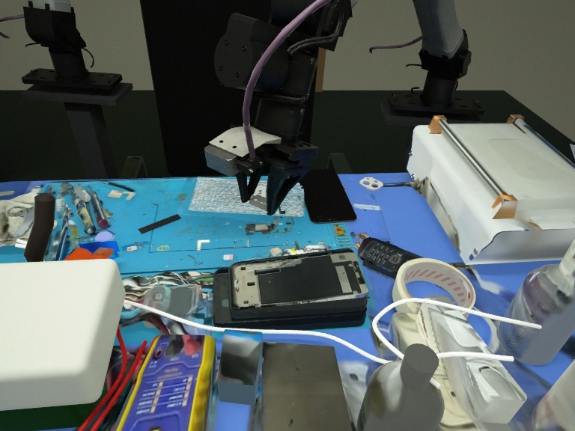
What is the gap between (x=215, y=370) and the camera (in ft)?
1.36

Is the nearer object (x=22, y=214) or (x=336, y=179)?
(x=22, y=214)

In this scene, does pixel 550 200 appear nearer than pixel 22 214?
Yes

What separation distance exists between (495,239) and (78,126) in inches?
36.10

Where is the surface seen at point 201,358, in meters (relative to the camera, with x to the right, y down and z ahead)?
(-0.082, 0.137, 0.397)

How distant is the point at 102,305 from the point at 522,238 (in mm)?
446

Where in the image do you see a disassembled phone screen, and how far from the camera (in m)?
(266, 289), 0.449 m

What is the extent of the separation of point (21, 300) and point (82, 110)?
727 mm

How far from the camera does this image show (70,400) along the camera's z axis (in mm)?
320

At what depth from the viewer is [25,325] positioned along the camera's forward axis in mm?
322

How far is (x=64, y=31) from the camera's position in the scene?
2.672ft

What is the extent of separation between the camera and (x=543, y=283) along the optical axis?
39.6 centimetres

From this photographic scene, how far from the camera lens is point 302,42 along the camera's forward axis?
438mm

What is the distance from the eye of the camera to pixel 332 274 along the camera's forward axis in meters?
0.46

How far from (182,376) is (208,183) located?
0.35 m

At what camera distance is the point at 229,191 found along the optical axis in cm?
65.4

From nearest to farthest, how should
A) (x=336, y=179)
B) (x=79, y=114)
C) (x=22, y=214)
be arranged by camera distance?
(x=22, y=214)
(x=336, y=179)
(x=79, y=114)

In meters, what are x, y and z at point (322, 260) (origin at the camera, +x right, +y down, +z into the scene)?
(0.041, 0.052, 0.482)

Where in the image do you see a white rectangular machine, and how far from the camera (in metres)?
(513,197), 0.476 metres
